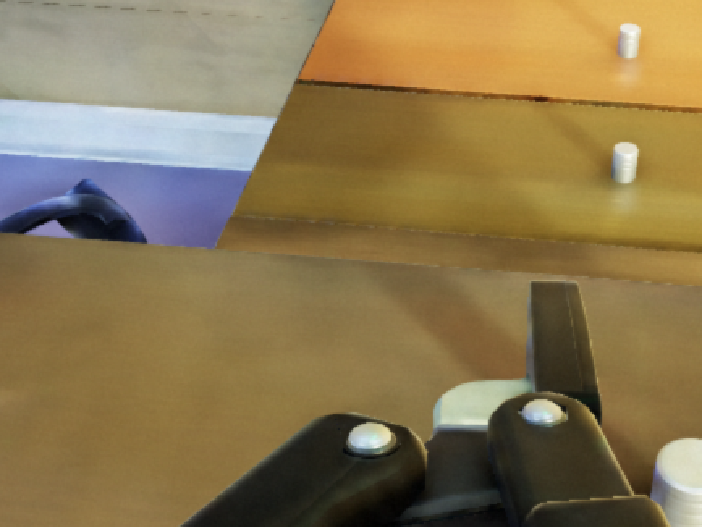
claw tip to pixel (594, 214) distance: 371 mm
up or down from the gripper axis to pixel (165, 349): Down
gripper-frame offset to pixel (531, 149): 13 mm to the left, 91 mm down, 407 mm forward
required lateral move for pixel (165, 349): Left
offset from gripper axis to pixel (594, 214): 15 mm to the right, 106 mm down
